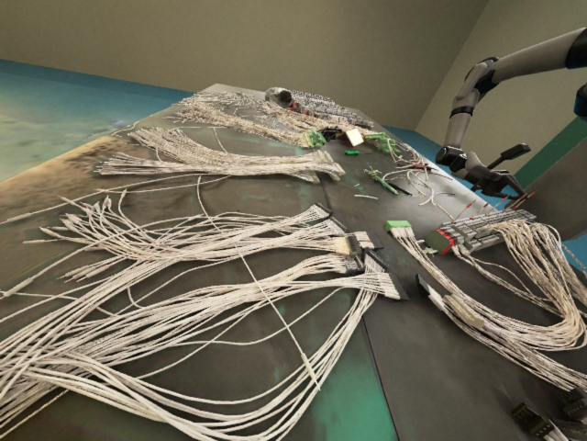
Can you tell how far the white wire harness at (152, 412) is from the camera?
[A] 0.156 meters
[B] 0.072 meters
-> A
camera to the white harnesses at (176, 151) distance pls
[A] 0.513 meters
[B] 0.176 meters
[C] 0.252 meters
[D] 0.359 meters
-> A
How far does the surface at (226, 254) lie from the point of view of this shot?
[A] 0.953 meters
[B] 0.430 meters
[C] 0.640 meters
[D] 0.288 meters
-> D
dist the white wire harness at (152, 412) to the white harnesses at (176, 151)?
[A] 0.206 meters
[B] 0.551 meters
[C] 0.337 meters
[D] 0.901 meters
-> B
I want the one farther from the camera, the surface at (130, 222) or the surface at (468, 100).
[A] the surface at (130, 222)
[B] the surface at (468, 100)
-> B
